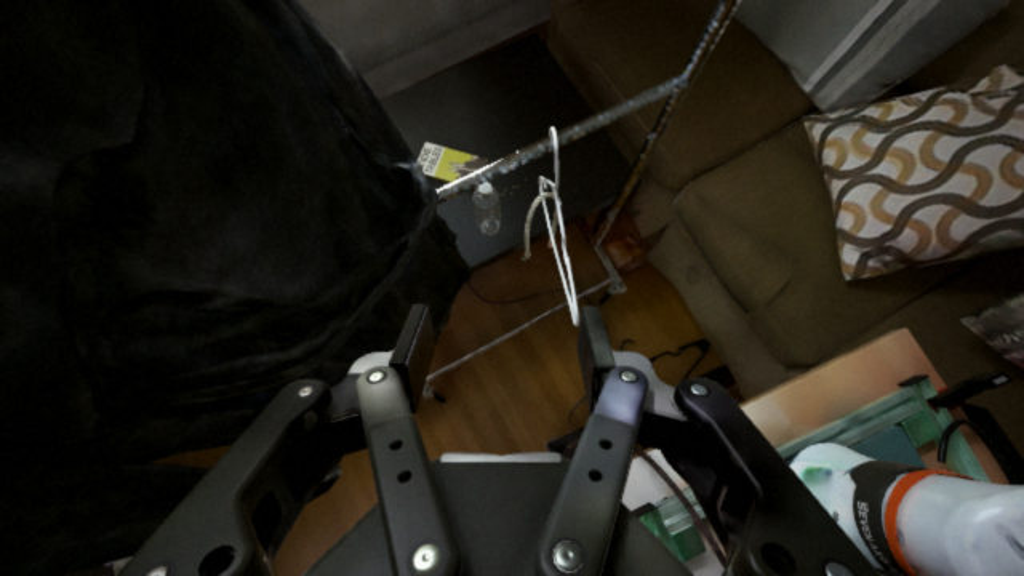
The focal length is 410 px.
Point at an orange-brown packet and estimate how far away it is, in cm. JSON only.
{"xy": [621, 250], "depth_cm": 147.9}
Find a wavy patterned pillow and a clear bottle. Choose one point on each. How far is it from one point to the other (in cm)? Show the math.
Wavy patterned pillow: at (938, 181), depth ≈ 90.4 cm
Clear bottle: at (484, 205), depth ≈ 87.7 cm
Gap across the image ≈ 99.7 cm
Depth gap = 90.4 - 87.7 = 2.7 cm
Straight-line distance = √(gap across the image² + depth gap²) = √(99.7² + 2.7²) = 99.7 cm
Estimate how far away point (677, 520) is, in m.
0.60
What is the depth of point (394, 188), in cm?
52.9
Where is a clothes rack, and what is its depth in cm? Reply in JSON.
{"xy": [684, 82], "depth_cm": 65.9}
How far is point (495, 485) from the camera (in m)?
0.09
